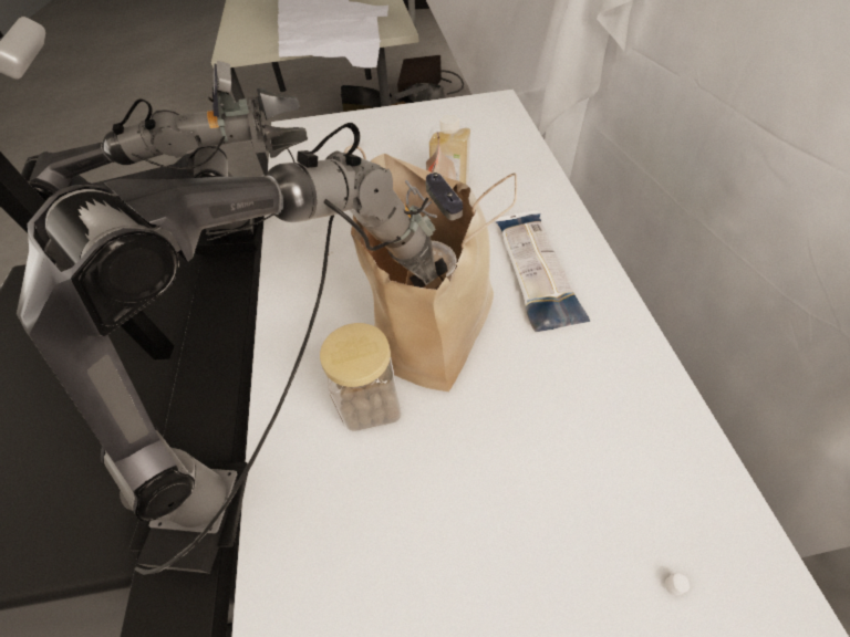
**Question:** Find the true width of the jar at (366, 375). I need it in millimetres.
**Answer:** about 87 mm

